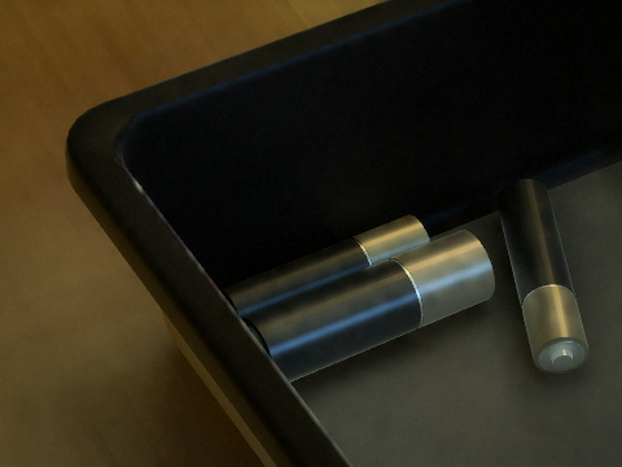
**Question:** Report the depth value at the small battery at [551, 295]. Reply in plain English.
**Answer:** Around 18.8 inches.

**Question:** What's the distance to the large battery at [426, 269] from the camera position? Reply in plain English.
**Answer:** The large battery at [426, 269] sits about 18.7 inches away.

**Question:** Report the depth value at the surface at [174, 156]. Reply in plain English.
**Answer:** 18.2 inches.

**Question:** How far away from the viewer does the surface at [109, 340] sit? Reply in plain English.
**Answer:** Around 19.0 inches.

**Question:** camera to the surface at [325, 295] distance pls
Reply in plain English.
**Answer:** It's about 18.5 inches away.

